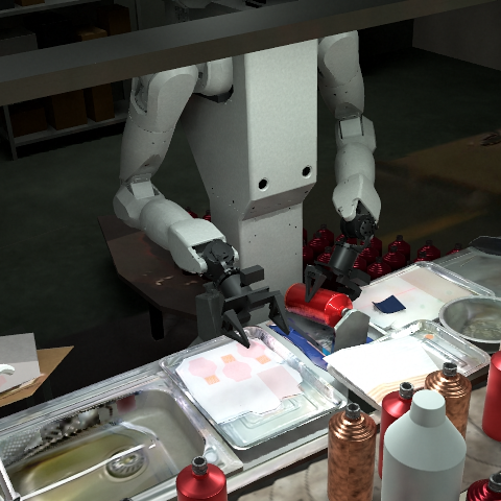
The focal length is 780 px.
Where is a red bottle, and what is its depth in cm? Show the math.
Position in the image: (329, 308)
Edges: (312, 321), (323, 288)
Span in the image = sqrt((323 - 312)**2 + (321 - 288)**2) = 35 px
Real span ~ 8.4 cm
Distance from the camera = focal length * real span / span in the image = 780 * 8.4 / 35 = 187.2 cm
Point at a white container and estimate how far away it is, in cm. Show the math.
Position in the image: (415, 452)
Edges: (384, 444), (466, 448)
Span in the image = sqrt((466 - 384)**2 + (448 - 444)**2) = 82 px
Real span ~ 11.7 cm
Distance from the camera = focal length * real span / span in the image = 780 * 11.7 / 82 = 111.3 cm
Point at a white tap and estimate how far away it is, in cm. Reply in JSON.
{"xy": [7, 493], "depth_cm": 134.3}
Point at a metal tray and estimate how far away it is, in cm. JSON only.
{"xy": [237, 436], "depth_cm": 160.4}
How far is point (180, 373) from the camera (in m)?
1.804
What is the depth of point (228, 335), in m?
1.563
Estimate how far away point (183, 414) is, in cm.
168.4
